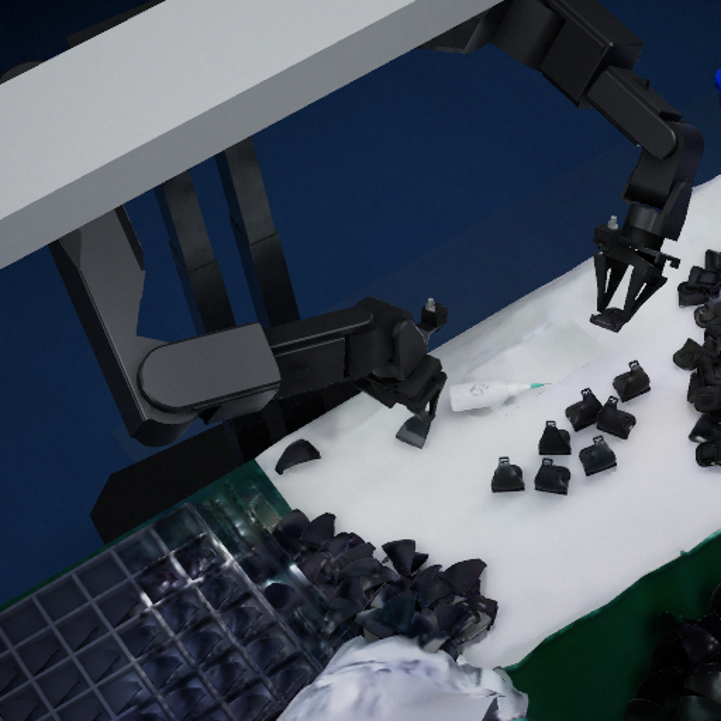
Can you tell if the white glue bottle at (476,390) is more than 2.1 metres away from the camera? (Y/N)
Y
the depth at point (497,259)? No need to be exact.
4.1 metres
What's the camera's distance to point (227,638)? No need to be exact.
2.5 metres
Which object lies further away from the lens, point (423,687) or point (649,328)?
point (649,328)
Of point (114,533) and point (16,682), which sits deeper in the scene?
point (114,533)
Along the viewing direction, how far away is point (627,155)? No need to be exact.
4.2 metres
